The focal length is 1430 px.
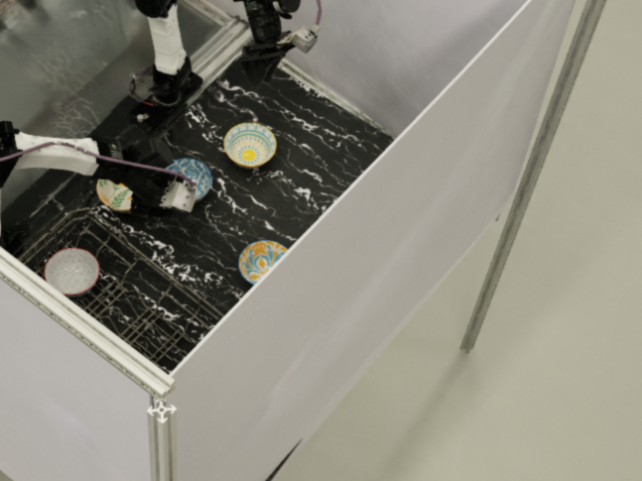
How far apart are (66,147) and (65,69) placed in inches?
25.69

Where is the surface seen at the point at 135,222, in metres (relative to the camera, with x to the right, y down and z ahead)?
(-0.423, -0.041, 3.250)

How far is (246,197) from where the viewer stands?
10.857ft

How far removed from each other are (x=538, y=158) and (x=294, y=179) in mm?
573

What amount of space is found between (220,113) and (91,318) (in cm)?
145.0

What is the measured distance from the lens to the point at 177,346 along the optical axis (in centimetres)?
309.5

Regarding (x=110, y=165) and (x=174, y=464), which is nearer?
(x=174, y=464)

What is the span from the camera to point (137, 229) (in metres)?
3.241

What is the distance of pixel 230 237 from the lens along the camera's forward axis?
10.663 ft

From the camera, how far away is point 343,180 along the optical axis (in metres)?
3.356

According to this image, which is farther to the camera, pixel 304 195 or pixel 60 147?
pixel 304 195

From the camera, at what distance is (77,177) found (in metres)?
3.306

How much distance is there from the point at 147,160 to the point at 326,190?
0.543m

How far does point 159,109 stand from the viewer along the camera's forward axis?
3.403 m

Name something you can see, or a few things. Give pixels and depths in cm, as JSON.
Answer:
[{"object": "dark wire dish rack", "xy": [144, 321], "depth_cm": 310.5}, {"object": "white bowl", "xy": [68, 278], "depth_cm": 312.9}]

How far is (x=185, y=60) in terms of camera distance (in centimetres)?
329.7

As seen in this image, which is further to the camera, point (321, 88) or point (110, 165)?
point (321, 88)

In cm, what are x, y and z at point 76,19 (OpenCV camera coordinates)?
(-60.7, -55.0, 354.3)
